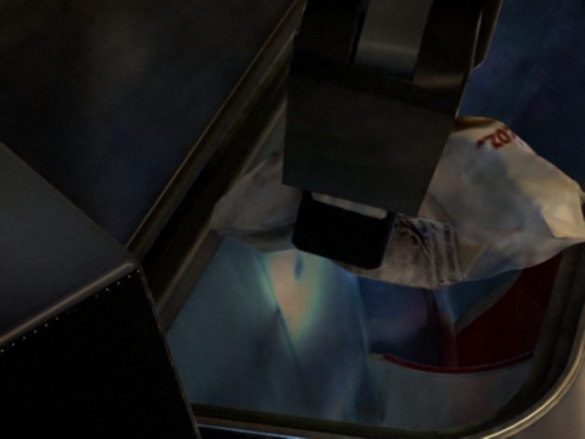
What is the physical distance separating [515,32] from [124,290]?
1.148 feet

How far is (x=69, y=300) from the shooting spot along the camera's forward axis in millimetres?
120

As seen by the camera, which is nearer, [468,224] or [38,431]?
[38,431]

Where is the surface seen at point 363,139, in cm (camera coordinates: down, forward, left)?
(-1.3, 20.7, -1.2)

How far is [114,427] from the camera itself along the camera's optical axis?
0.424ft

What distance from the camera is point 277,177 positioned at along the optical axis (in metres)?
0.292

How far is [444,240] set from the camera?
30.0cm

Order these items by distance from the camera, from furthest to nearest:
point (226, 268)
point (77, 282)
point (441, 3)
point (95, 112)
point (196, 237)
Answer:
1. point (226, 268)
2. point (196, 237)
3. point (95, 112)
4. point (441, 3)
5. point (77, 282)

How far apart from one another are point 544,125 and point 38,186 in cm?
35.7

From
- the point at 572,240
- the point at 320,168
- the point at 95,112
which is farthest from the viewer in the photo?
the point at 95,112

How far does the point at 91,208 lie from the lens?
0.305m

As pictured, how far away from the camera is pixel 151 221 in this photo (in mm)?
324

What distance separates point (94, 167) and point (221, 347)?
0.072m

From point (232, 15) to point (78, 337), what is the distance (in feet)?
0.855

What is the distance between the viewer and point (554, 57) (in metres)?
0.451

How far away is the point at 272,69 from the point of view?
0.395 metres

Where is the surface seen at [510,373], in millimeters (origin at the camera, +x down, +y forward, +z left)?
(50, 405, -71)

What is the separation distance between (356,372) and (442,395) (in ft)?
0.142

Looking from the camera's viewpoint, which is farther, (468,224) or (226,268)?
(226,268)

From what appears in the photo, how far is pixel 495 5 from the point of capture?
0.750ft

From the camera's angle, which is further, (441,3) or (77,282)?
(441,3)

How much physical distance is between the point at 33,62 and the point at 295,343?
14.6cm

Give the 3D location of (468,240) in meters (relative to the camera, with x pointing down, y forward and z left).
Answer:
(0.005, 0.294, -0.042)
